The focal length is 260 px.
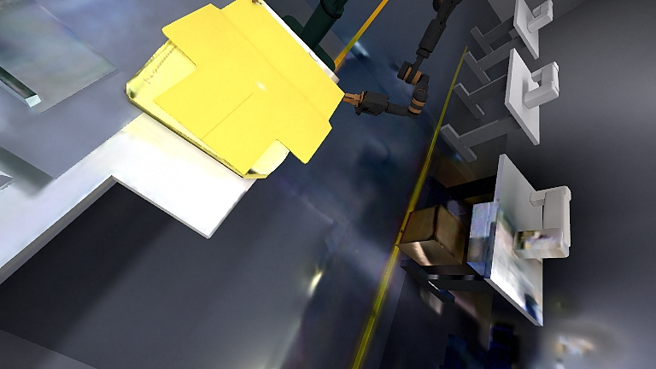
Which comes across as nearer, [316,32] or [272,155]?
[272,155]

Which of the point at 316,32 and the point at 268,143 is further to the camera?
the point at 316,32

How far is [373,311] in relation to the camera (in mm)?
1907

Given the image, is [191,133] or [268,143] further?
[268,143]

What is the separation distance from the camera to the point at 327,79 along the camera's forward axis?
99.5 centimetres

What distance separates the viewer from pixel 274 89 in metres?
0.907

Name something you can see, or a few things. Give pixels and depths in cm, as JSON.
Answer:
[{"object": "yellow sheet", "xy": [274, 96], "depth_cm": 89.9}]

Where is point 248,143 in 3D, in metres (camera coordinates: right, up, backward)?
(-0.246, 0.129, -0.803)

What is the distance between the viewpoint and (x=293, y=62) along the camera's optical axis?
946 millimetres

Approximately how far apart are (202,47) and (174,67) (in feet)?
0.373

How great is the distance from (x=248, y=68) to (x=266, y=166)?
13.51 inches

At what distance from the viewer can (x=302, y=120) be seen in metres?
0.941

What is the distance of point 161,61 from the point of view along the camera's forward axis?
725 mm

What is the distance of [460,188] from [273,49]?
2230 mm

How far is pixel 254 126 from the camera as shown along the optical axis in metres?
0.829

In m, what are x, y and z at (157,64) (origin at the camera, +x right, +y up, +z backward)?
(-0.474, 0.334, -0.718)

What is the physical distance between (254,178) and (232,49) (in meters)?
0.441

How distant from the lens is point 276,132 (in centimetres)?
86.6
